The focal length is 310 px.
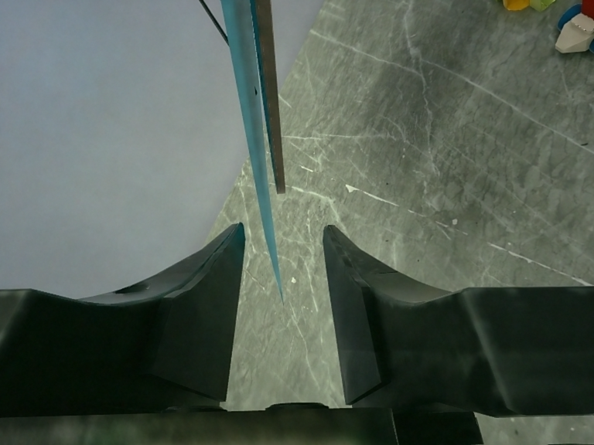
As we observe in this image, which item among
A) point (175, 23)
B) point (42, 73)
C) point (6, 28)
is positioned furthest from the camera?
point (175, 23)

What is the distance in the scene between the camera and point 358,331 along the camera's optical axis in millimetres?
82

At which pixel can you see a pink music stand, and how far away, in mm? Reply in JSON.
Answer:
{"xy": [270, 94], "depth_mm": 115}

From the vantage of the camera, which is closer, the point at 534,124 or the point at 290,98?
the point at 534,124

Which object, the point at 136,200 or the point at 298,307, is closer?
the point at 298,307

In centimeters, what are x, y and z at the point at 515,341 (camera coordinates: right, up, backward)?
(2.3, -1.2, -3.2)

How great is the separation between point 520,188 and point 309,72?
44.4 centimetres

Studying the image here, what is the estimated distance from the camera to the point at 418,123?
441mm

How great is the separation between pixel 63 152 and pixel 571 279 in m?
0.682

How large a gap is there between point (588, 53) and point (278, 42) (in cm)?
50.2

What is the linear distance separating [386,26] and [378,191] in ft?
0.987

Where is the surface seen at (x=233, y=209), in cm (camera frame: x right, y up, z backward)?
(-13.6, 2.7, -65.8)

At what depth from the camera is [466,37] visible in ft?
1.406

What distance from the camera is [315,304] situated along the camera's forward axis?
471 millimetres

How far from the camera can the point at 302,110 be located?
1.977 ft

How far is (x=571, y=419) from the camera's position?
0.275 metres

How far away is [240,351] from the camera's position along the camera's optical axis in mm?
543

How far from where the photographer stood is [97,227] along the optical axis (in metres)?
0.556
